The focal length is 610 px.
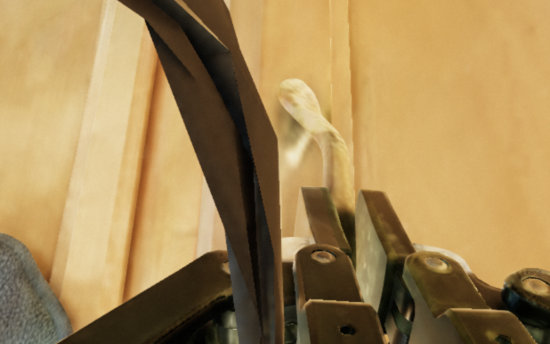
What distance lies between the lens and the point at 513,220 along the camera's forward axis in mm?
273

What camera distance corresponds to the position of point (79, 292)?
0.41 metres

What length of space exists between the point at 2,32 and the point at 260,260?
24.13 inches

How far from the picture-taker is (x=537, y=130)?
31.5 centimetres

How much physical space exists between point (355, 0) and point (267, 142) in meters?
0.25

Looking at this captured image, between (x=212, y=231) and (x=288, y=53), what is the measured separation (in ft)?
0.24

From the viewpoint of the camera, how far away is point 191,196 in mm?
465

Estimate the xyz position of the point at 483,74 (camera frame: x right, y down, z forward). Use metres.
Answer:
(0.101, -0.047, 0.308)

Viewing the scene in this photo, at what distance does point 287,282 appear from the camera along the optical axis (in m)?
0.12

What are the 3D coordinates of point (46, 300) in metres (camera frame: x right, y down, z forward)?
(-0.159, 0.089, 0.408)

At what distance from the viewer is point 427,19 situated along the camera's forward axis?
0.984 feet

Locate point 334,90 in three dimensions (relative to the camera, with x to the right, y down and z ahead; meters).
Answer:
(0.021, -0.030, 0.228)

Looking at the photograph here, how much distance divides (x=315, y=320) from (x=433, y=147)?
0.18 m

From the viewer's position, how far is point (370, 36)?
268 mm

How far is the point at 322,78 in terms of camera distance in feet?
0.73

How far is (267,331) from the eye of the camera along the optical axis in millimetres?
36
